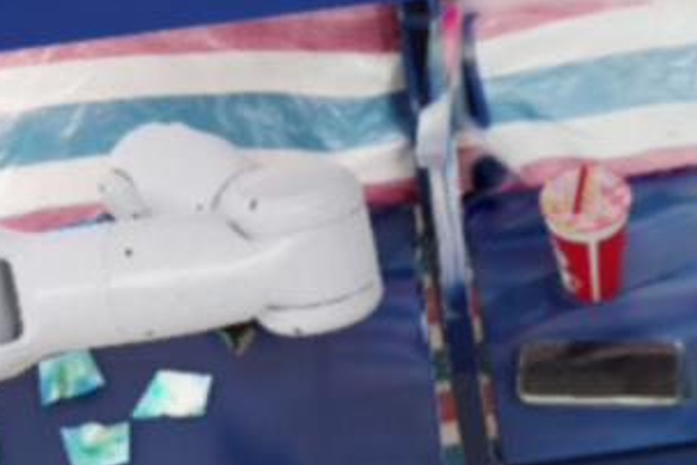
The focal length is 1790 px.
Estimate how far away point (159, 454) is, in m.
1.88
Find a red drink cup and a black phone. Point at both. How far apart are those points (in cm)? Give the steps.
Red drink cup: at (573, 199), depth ~ 185.9 cm
Black phone: at (619, 362), depth ~ 189.4 cm
Gap in the image plane ~ 17.6 cm
Depth gap = 189.4 - 185.9 = 3.5 cm
Total distance = sqrt(gap in the image plane**2 + depth gap**2) = sqrt(17.6**2 + 3.5**2) = 17.9 cm
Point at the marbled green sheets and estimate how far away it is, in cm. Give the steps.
Position in the image: (74, 374)
Edges: (41, 382), (96, 366)
Size in the image = sqrt((96 - 41)**2 + (382 - 366)**2) = 57 px
True size ~ 6.0 cm
Distance from the camera = focal length * true size / size in the image = 1790 * 6.0 / 57 = 188.4 cm
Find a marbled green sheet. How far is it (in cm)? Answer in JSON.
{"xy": [192, 387], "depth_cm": 191.5}
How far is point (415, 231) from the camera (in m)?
2.03
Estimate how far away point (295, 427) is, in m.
1.89
